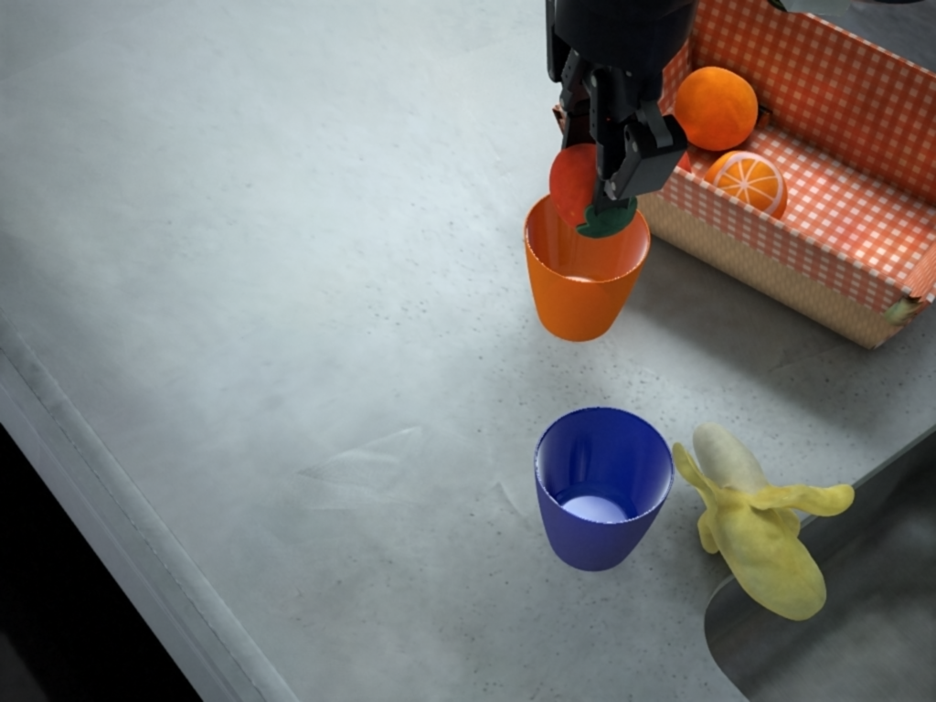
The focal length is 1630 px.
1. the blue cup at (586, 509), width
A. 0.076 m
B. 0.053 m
A
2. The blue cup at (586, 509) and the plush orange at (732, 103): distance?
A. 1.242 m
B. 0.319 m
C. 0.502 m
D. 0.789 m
B
